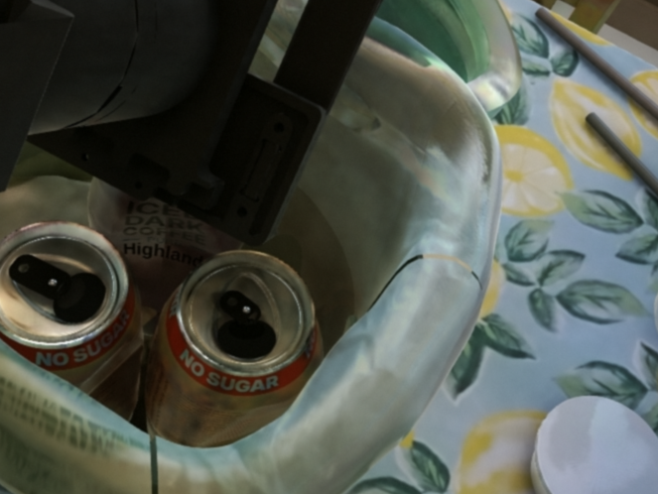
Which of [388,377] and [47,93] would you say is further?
[388,377]

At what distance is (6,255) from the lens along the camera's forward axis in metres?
0.369

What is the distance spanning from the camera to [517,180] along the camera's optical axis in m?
0.639

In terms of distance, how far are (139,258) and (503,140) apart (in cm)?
30.6

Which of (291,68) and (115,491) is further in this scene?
(291,68)

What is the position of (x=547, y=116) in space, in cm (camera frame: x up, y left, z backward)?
(9.1, -15.2, -67.4)

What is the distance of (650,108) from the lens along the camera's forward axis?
69.0 cm

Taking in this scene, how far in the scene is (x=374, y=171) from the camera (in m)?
0.375

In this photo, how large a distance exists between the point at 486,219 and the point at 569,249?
1.029 ft

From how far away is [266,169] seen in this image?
0.308 metres

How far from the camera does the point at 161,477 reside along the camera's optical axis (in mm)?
282

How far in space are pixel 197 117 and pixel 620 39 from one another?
5.607 feet

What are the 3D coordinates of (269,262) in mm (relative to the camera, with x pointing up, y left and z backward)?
(-6, 24, -386)

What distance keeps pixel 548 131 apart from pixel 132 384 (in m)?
0.362

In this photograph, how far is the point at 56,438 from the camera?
0.934 feet

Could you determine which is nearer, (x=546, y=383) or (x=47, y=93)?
(x=47, y=93)

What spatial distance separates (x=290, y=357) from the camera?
1.208ft

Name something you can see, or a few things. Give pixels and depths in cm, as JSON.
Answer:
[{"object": "straw", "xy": [622, 151], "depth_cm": 66.2}, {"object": "small tub", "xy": [570, 460], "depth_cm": 50.9}]
